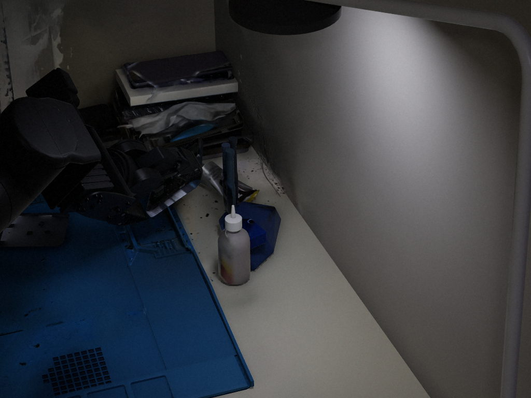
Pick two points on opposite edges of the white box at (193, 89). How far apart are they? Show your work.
Physical span ≈ 16.6 cm
Endpoints: (120, 88), (237, 90)
Apparent span = √((237 - 120)² + (90 - 88)²) = 117 px
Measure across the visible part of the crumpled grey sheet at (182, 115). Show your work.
Physical span ≈ 15.7 cm
Endpoints: (124, 127), (235, 105)
Apparent span = √((235 - 124)² + (127 - 105)²) = 113 px
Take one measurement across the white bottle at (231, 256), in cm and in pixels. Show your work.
Physical span ≈ 3.7 cm
Endpoints: (218, 256), (249, 256)
Apparent span = 249 - 218 = 31 px
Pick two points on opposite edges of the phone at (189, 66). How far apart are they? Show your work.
Physical span ≈ 14.5 cm
Endpoints: (129, 75), (228, 61)
Apparent span = √((228 - 129)² + (75 - 61)²) = 100 px
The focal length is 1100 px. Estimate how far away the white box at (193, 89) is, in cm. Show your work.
Distance from the camera = focal length × physical span / apparent span = 1100 × 16.6 / 117 = 156.1 cm
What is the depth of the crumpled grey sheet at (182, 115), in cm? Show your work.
Distance from the camera = focal length × physical span / apparent span = 1100 × 15.7 / 113 = 152.8 cm
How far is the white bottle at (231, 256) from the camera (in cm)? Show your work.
Distance from the camera = focal length × physical span / apparent span = 1100 × 3.7 / 31 = 131.3 cm
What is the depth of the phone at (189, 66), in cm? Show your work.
Distance from the camera = focal length × physical span / apparent span = 1100 × 14.5 / 100 = 159.5 cm
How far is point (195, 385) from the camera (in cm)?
117.4
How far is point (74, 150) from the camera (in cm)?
100.4
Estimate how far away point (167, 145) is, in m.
1.508
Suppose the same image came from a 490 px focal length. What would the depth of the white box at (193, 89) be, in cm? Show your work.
Distance from the camera = focal length × physical span / apparent span = 490 × 16.6 / 117 = 69.5 cm
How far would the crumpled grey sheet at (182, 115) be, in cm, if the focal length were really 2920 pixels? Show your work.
Distance from the camera = focal length × physical span / apparent span = 2920 × 15.7 / 113 = 405.7 cm
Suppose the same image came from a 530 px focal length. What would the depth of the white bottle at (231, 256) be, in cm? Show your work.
Distance from the camera = focal length × physical span / apparent span = 530 × 3.7 / 31 = 63.3 cm
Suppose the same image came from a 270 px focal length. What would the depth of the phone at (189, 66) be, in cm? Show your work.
Distance from the camera = focal length × physical span / apparent span = 270 × 14.5 / 100 = 39.1 cm
